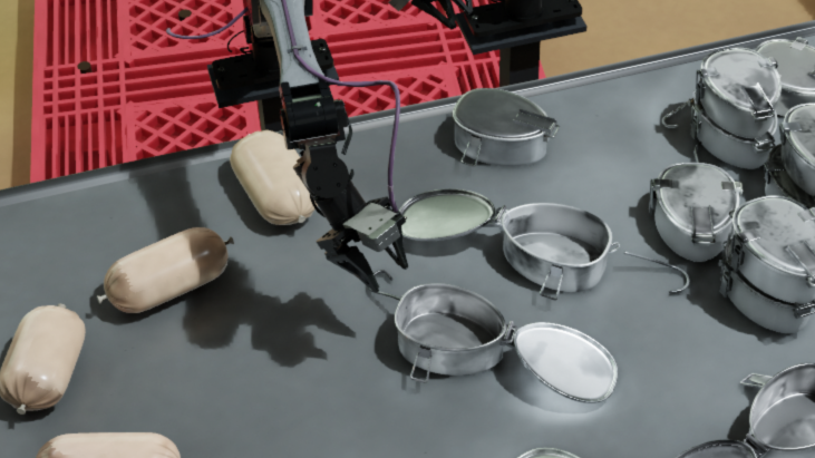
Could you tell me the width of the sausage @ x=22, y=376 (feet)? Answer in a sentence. To grasp the sausage @ x=22, y=376, the gripper must open about 0.3 ft.
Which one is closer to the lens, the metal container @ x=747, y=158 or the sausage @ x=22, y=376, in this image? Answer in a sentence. The metal container @ x=747, y=158 and the sausage @ x=22, y=376 differ in depth, and the closer of them is the sausage.
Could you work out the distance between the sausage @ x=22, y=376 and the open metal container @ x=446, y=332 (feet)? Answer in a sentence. The 3D distance between the sausage @ x=22, y=376 and the open metal container @ x=446, y=332 comes to 2.0 ft.
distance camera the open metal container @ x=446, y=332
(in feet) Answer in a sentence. The distance between the lens and the open metal container @ x=446, y=332 is 7.4 ft.
